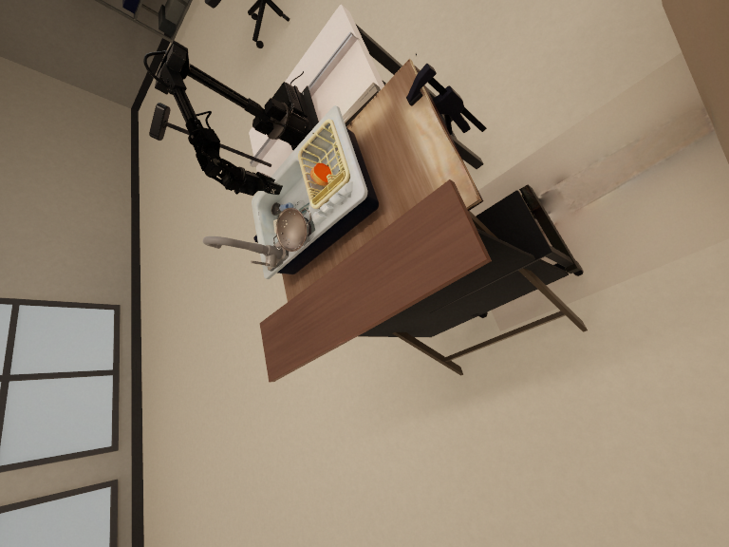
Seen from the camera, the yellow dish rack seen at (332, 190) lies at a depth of 803 mm.
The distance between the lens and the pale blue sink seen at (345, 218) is 807 mm.
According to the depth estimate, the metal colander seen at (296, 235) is 876 mm from the camera.
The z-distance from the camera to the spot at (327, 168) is 895 mm.
